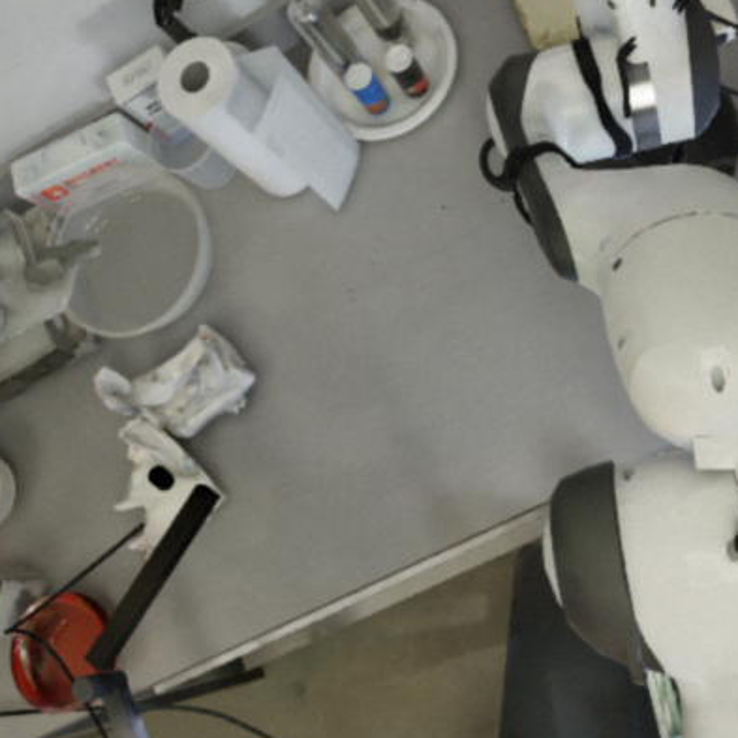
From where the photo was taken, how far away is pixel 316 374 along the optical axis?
1.39 meters

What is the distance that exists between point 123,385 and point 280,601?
0.37 m

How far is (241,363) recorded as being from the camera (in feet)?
4.67

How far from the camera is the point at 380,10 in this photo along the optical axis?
1.32 meters

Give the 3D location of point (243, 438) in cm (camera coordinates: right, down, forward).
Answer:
(-18.0, 9.8, 141.1)

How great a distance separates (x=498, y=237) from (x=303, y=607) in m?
0.57

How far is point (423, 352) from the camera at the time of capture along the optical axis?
1.34 metres

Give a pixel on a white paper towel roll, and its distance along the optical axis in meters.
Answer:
[271,121], 1.185 meters

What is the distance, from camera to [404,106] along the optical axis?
141.3cm

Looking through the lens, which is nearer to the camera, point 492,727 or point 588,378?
point 588,378

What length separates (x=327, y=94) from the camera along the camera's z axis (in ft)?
4.76

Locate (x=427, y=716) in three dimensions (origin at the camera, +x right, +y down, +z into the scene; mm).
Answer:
(127, 753, 2182)

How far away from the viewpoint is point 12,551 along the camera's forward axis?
4.942ft

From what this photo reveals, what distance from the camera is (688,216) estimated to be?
0.55m

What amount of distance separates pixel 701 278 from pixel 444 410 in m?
0.81

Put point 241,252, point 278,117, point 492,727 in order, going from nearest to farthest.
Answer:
point 278,117
point 241,252
point 492,727

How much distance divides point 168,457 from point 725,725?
976 mm

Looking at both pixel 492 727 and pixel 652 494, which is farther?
pixel 492 727
